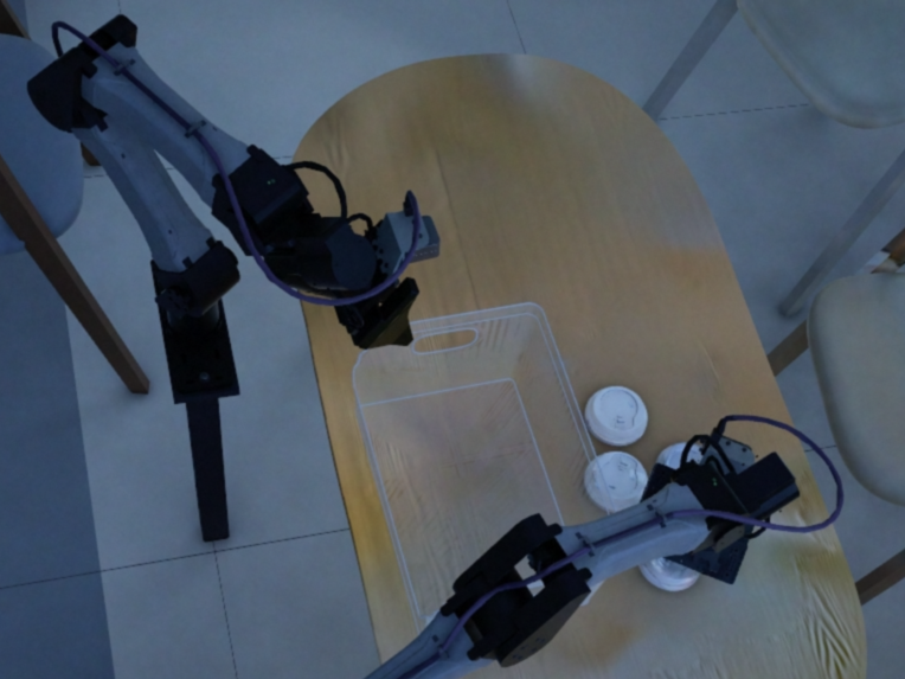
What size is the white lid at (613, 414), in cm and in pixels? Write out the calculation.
Physical size ≈ 7.8 cm
Edge pixels: (585, 414), (646, 414)
Apparent size = 646 - 585 = 61 px
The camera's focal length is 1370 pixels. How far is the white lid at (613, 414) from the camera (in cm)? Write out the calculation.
Distance from the camera = focal length · physical size / apparent size = 1370 · 7.8 / 61 = 175.2 cm
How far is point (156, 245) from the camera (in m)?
1.57
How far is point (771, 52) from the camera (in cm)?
241.0
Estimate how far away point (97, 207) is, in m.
2.52
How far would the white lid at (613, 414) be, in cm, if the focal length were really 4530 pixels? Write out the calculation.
Distance from the camera = focal length · physical size / apparent size = 4530 · 7.8 / 61 = 579.2 cm
